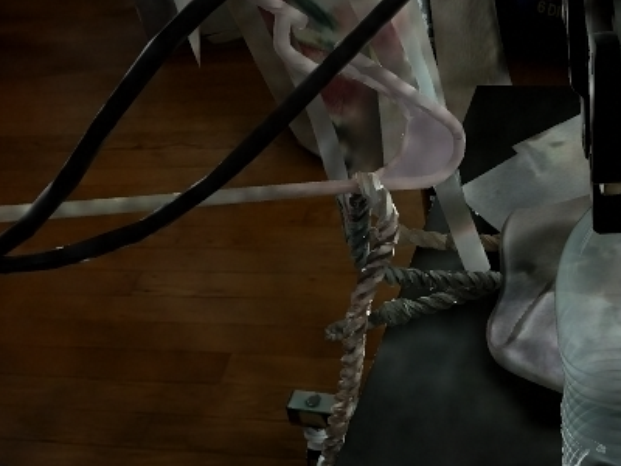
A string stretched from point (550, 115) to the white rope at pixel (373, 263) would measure 35 centimeters.
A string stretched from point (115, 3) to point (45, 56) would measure 23 centimeters.
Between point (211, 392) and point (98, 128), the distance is 106 centimeters.
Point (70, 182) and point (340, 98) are 39 centimeters apart.
